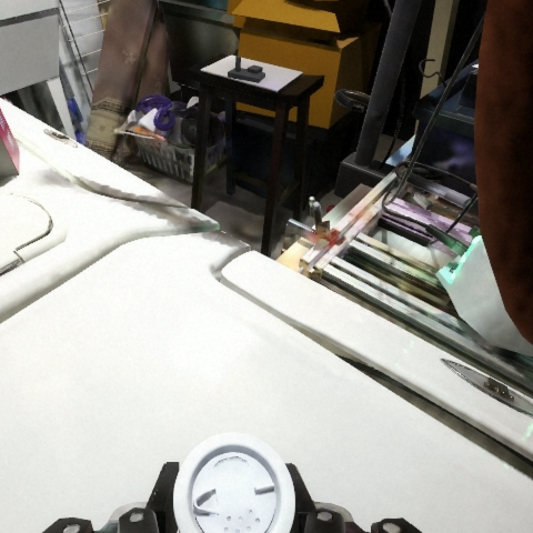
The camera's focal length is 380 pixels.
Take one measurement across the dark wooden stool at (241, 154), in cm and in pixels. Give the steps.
Real size ≈ 46.9 cm
Endpoints: (195, 147), (305, 165)
Size in the image = √((305 − 195)² + (165 − 147)²) = 111 px
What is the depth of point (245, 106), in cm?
180.4
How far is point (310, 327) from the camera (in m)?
0.326
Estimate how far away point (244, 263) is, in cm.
41.6
